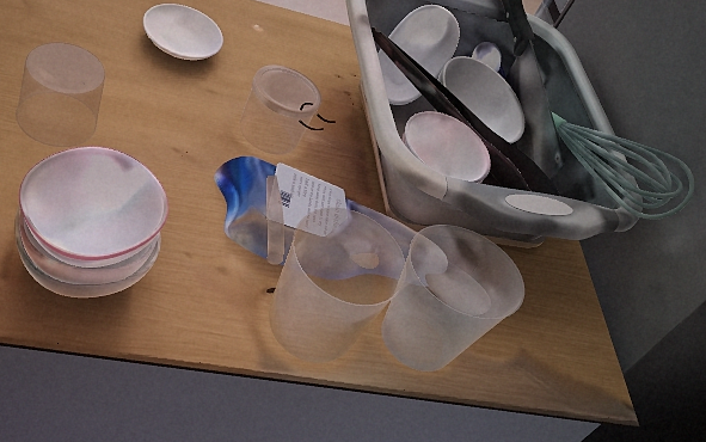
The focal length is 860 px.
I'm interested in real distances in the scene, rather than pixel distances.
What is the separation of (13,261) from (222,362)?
0.18 m

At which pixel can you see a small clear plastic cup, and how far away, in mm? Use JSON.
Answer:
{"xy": [49, 85], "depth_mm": 732}

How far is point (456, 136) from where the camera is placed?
86.7cm

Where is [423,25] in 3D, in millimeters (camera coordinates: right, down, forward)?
(79, -218, 961)

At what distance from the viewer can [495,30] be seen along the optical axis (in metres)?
1.02

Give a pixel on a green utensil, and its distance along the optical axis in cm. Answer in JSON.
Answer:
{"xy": [576, 140], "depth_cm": 93.0}

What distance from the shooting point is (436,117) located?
859 mm

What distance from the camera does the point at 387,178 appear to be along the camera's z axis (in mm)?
886

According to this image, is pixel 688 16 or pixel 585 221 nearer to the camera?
pixel 585 221

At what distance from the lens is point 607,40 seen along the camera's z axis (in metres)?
1.01

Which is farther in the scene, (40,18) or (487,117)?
(487,117)

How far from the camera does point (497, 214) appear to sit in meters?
0.77

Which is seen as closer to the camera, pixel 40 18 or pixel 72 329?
pixel 72 329

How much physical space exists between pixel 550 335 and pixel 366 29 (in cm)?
36.0

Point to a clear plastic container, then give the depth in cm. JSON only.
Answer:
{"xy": [318, 272], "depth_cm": 76.8}

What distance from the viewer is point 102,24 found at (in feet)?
3.00

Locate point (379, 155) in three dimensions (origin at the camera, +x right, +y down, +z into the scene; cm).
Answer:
(2.8, -6.9, 91.5)

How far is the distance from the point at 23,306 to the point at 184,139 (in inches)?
9.86

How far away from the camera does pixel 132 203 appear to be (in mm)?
694

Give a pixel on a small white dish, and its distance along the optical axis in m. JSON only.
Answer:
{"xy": [170, 20], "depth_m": 0.941}

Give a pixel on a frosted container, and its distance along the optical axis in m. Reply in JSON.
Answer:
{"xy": [480, 265], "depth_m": 0.758}

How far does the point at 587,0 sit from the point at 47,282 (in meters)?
0.74
